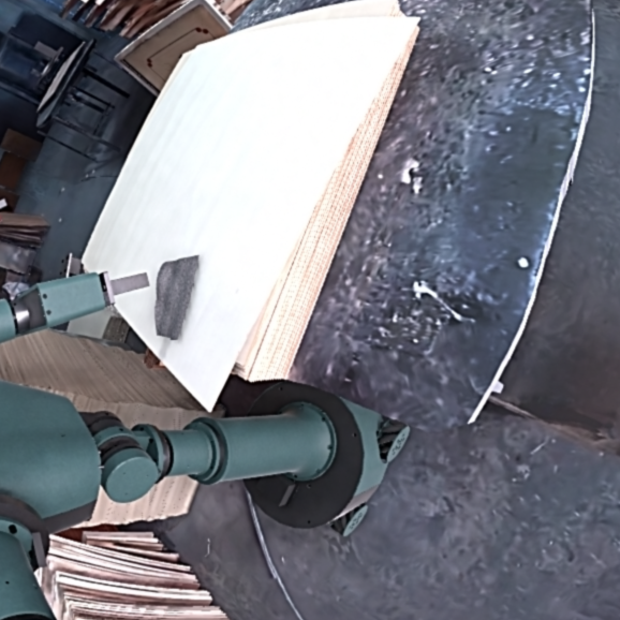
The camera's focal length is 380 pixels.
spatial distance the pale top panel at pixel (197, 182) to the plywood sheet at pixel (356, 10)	0.398 metres.
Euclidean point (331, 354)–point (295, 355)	0.055 metres.
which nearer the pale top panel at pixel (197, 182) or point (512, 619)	The pale top panel at pixel (197, 182).
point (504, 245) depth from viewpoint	0.386 metres.
